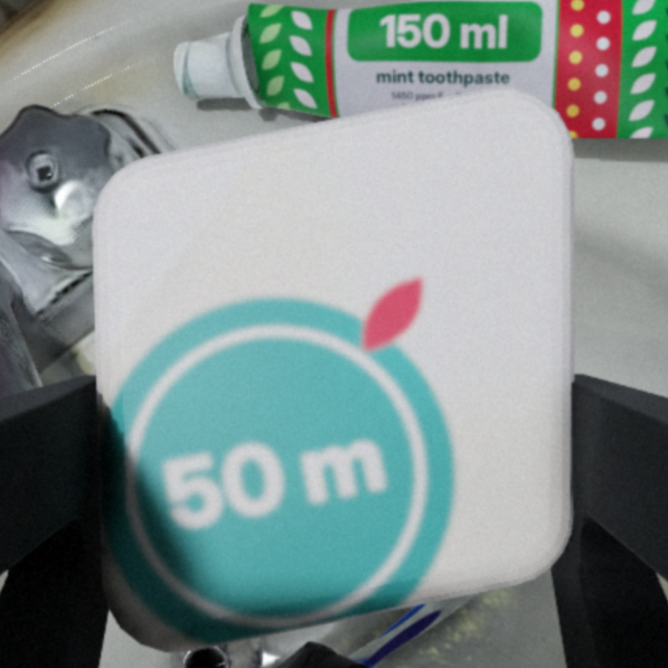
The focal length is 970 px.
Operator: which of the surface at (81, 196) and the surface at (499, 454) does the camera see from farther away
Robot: The surface at (81, 196).
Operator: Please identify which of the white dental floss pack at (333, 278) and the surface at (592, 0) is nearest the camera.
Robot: The white dental floss pack at (333, 278).
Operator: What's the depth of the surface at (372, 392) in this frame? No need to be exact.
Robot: 0.08 meters.
